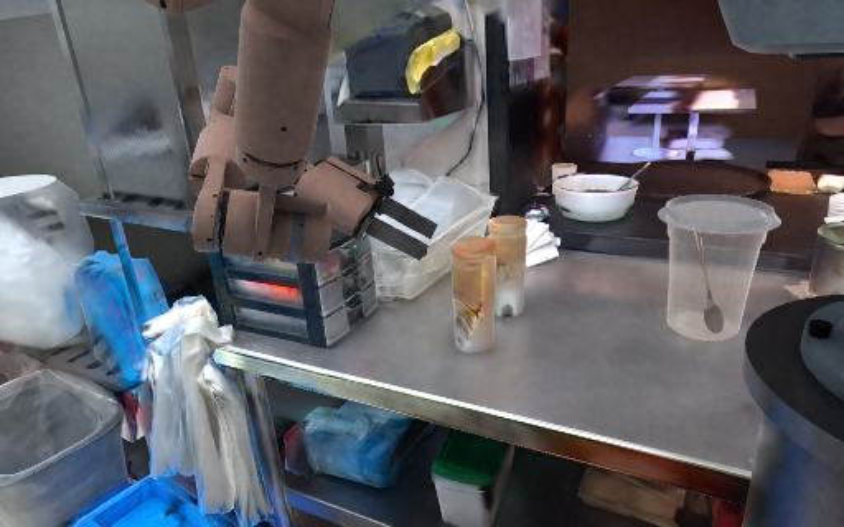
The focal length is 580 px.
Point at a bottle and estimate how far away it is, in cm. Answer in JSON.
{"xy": [480, 293], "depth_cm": 83.7}
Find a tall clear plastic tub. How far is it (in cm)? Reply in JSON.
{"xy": [711, 261], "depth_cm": 80.5}
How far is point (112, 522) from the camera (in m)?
1.164
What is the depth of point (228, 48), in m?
1.027
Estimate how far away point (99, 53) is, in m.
1.013
